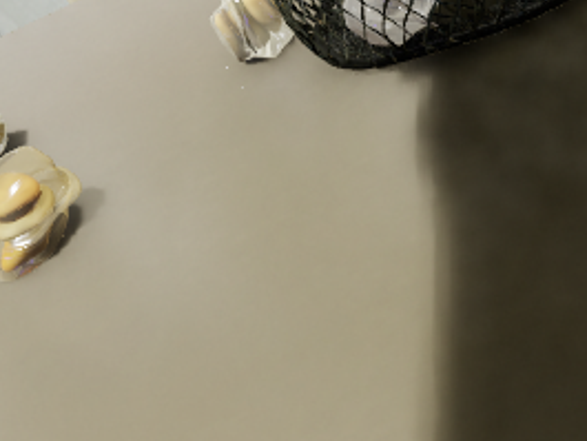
Point (346, 207) is how far from the camera?
(1) 403 mm
(2) 839 mm
(3) 279 mm
(4) 582 mm
3

Distance from point (346, 207) to the black mesh basket at pixel (326, 5)?
(1) 251 mm
(2) 91 mm
(3) 417 mm
(4) 152 mm
4

distance from point (424, 149) to point (266, 140)?
(1) 77 mm
(2) 201 mm
(3) 125 mm
(4) 48 mm
1

the depth at the black mesh basket at pixel (326, 5)?
(1) 393 mm
(2) 264 mm
1

I need the actual distance from point (191, 375) to point (517, 236), not the on-screen one.
(1) 107 mm
(2) 471 mm
(3) 986 mm
(4) 225 mm
1

Estimate how far from the lens point (424, 149) is.
(1) 590 mm
(2) 409 mm
(3) 283 mm
(4) 852 mm
3

I want the one farther from the camera, point (306, 311) or point (266, 140).
(1) point (306, 311)
(2) point (266, 140)
2

Please report the distance between the lens and point (191, 375).
(1) 254 mm
(2) 99 mm
(3) 407 mm
(4) 159 mm
1

